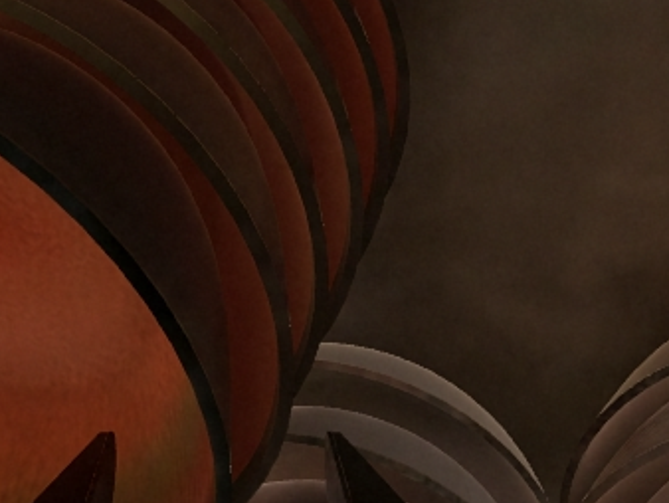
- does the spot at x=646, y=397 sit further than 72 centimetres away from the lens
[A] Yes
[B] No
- [B]
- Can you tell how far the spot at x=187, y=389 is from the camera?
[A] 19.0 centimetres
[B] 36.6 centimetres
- [A]
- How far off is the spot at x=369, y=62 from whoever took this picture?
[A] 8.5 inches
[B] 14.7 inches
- [A]
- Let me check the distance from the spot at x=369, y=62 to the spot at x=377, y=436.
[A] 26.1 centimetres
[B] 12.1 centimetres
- [B]
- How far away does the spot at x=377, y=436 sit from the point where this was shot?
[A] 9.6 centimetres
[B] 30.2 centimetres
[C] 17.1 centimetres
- [B]
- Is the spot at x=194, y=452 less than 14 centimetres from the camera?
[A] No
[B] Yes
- [A]
